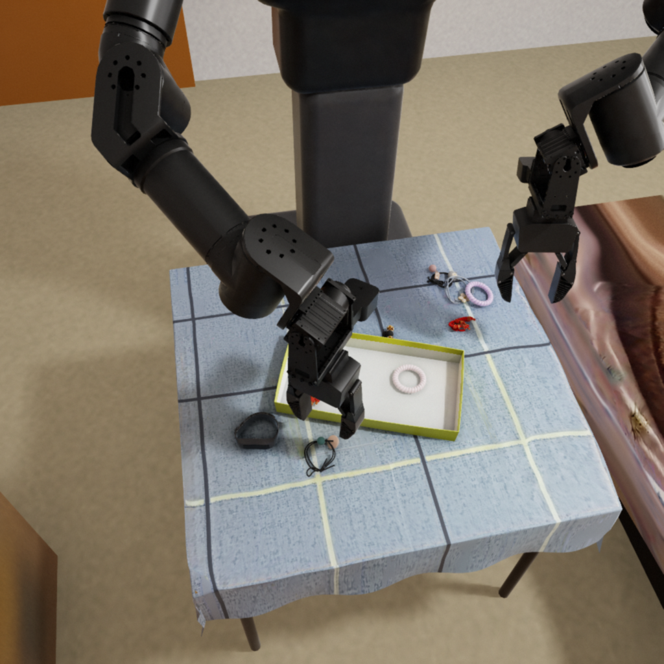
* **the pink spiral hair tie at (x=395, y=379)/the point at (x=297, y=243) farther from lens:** The pink spiral hair tie at (x=395, y=379)
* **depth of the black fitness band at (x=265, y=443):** 99.2 cm
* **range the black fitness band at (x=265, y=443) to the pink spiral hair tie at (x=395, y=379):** 23.6 cm
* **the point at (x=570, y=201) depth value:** 87.5 cm
